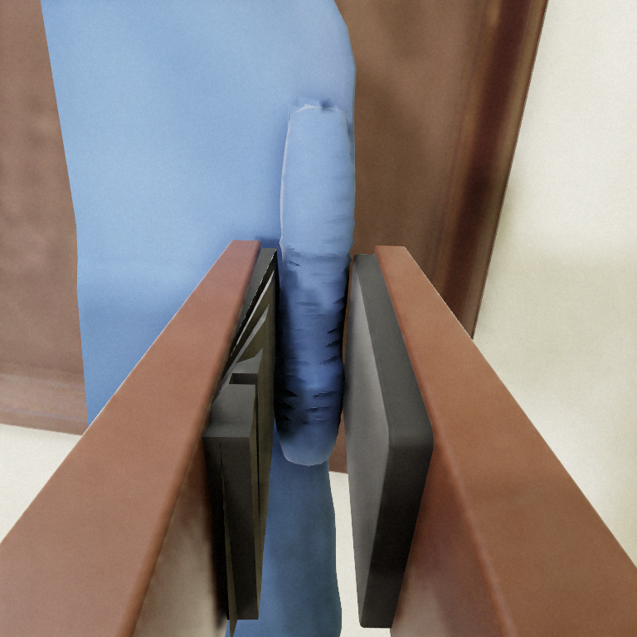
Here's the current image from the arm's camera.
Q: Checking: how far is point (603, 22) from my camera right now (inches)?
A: The camera is 8.3in from point (603, 22).
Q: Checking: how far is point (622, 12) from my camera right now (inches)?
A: The camera is 8.3in from point (622, 12).
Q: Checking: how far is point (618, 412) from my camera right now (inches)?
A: The camera is 9.7in from point (618, 412).
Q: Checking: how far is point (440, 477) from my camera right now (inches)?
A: The camera is 1.1in from point (440, 477).
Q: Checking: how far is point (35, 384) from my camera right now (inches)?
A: The camera is 9.3in from point (35, 384).
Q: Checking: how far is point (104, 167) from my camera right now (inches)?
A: The camera is 2.8in from point (104, 167).
